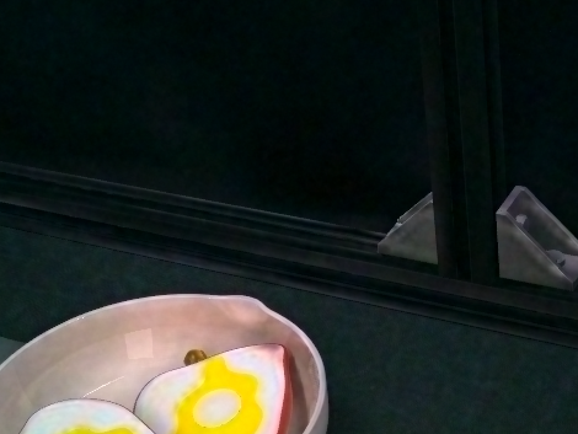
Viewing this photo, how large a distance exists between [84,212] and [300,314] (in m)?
0.11

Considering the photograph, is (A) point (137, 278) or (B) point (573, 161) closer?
(B) point (573, 161)

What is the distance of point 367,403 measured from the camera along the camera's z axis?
50.2 centimetres

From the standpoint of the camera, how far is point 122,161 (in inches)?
24.29

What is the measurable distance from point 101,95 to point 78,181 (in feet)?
0.14

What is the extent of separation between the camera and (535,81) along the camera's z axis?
493 mm

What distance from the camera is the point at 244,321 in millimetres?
509

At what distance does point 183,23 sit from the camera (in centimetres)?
55.5

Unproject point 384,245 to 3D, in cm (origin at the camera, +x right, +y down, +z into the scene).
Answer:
(3.5, 1.0, 53.9)

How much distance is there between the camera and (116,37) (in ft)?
1.89

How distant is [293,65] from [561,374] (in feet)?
0.48

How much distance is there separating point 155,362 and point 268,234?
74 millimetres

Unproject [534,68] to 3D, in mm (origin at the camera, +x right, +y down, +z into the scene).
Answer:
(81, -49, 491)

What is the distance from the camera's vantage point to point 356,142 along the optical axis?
0.55m

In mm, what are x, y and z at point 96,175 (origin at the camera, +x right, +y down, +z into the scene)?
(-82, -18, 631)

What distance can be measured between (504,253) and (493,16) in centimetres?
8.5

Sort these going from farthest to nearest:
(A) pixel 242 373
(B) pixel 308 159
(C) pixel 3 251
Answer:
(C) pixel 3 251, (B) pixel 308 159, (A) pixel 242 373

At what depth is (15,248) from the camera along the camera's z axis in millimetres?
615

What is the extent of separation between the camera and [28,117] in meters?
0.62

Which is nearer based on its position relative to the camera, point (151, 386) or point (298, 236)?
point (151, 386)

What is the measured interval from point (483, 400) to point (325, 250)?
9.0 centimetres

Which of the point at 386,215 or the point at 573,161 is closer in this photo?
the point at 573,161

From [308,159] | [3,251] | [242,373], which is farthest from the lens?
[3,251]
